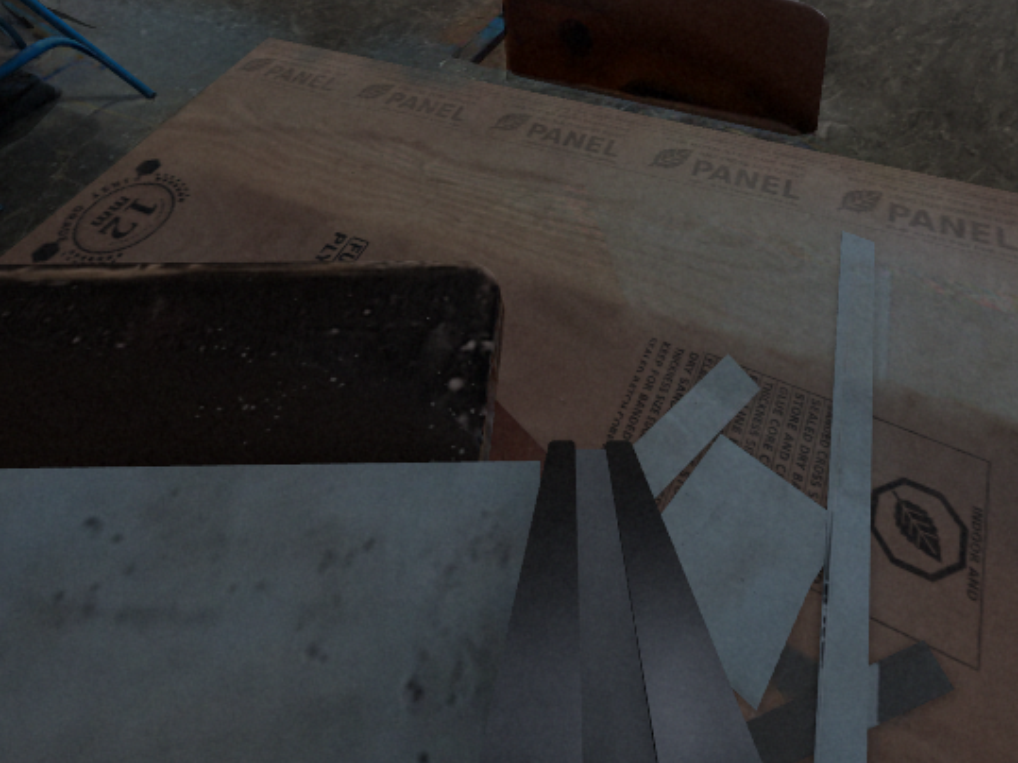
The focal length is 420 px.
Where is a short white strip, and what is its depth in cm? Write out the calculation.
Location: (677, 427)
Edge pixels: (672, 407), (707, 442)
Apparent span = sqrt((707 - 672)**2 + (442 - 407)**2) = 49 px
Physical span ~ 6.8 cm
Distance = focal length * physical span / apparent span = 420 * 6.8 / 49 = 58.3 cm
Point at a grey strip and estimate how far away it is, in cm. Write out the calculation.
Location: (913, 677)
Edge pixels: (869, 696), (939, 664)
Apparent span = sqrt((939 - 869)**2 + (696 - 664)**2) = 77 px
Physical span ~ 8.9 cm
Distance = focal length * physical span / apparent span = 420 * 8.9 / 77 = 48.5 cm
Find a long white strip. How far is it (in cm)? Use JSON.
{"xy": [852, 626], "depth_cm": 48.5}
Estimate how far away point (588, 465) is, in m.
0.064
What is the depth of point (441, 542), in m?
0.095
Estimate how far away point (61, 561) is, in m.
0.096
